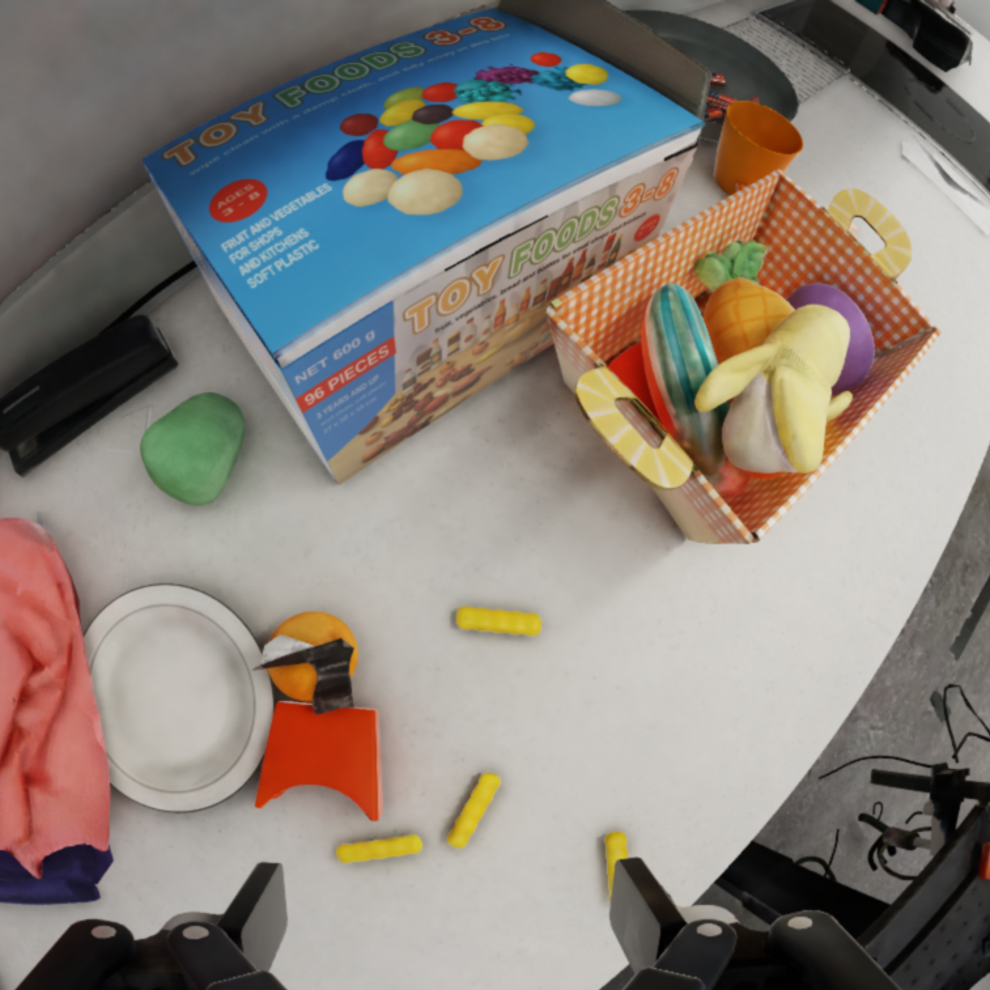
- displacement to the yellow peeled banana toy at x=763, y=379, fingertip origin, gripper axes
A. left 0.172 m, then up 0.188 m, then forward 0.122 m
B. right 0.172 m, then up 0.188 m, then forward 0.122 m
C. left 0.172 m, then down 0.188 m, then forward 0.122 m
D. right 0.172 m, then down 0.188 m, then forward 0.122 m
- B
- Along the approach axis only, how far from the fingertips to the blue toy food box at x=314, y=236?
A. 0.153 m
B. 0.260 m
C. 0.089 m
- C
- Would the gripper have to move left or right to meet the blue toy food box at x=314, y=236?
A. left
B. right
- A
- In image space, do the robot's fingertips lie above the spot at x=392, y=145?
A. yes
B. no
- B
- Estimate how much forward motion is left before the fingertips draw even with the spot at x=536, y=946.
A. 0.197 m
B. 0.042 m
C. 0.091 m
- A
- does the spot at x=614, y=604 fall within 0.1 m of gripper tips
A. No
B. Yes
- A
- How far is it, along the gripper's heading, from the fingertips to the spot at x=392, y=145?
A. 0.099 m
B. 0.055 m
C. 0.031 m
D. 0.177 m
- A
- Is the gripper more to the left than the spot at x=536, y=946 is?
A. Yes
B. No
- A
